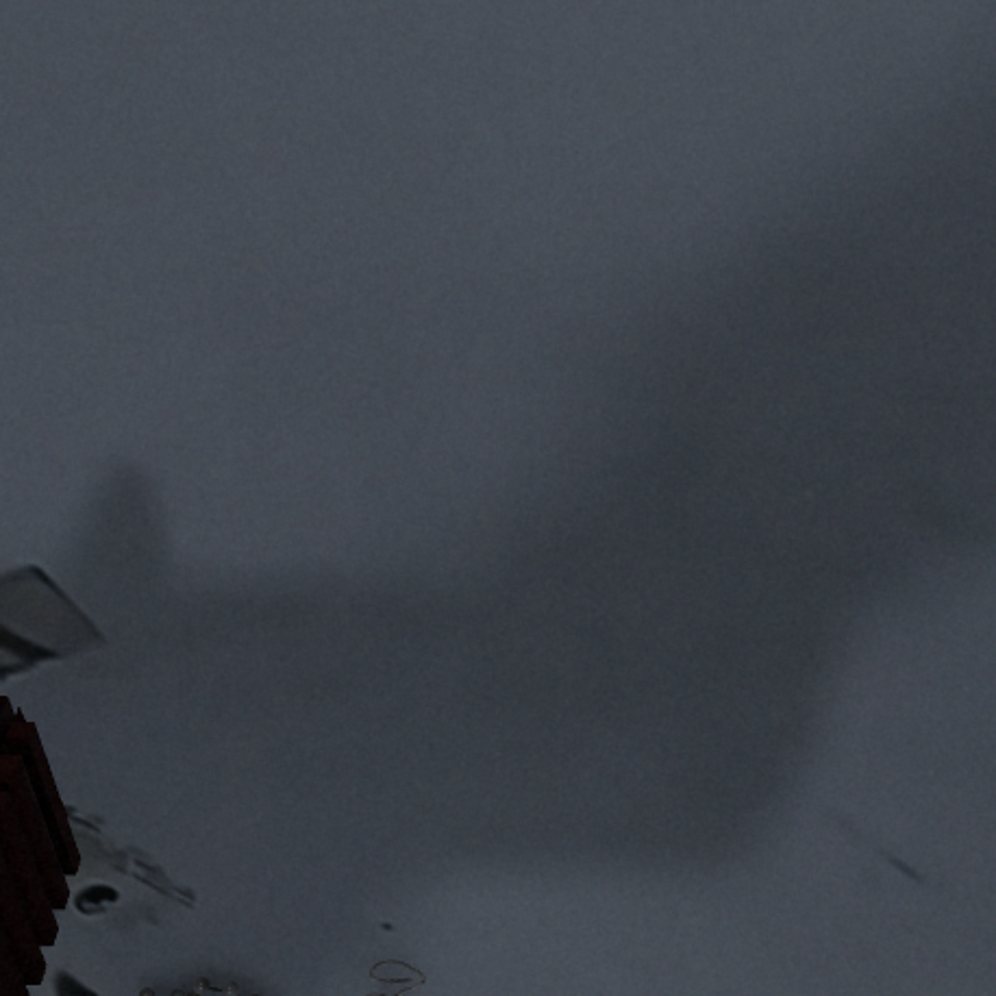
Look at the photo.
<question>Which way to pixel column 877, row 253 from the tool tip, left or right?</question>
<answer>Right</answer>
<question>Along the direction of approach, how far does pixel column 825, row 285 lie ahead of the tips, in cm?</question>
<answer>8.7 cm</answer>
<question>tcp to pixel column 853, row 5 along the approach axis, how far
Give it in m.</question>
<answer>0.087 m</answer>
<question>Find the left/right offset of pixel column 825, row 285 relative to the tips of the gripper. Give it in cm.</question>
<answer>Right by 4.6 cm</answer>
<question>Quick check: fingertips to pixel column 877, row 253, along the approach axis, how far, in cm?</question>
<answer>8.7 cm</answer>
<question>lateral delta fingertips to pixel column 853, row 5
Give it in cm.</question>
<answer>Right by 4.2 cm</answer>
